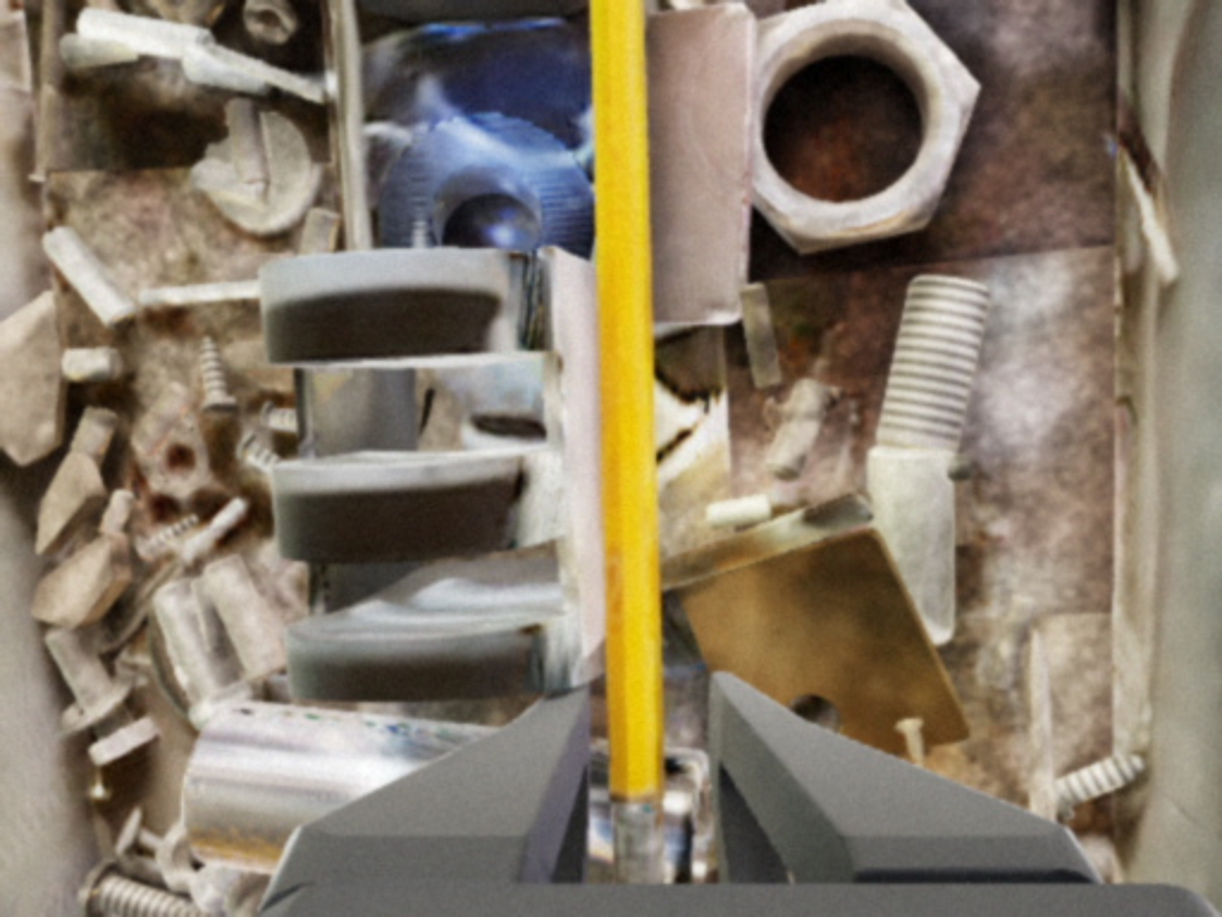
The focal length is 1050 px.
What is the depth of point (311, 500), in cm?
12.6
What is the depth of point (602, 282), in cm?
15.4
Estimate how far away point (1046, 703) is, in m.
0.169
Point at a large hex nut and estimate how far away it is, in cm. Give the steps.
Position in the image: (836, 27)
Edge pixels: (754, 126), (966, 126)
Span in pixels = 966 - 754 = 212 px
Real span ≈ 3.2 cm
Depth = focal length · real span / span in pixels = 1050 · 3.2 / 212 = 15.8 cm
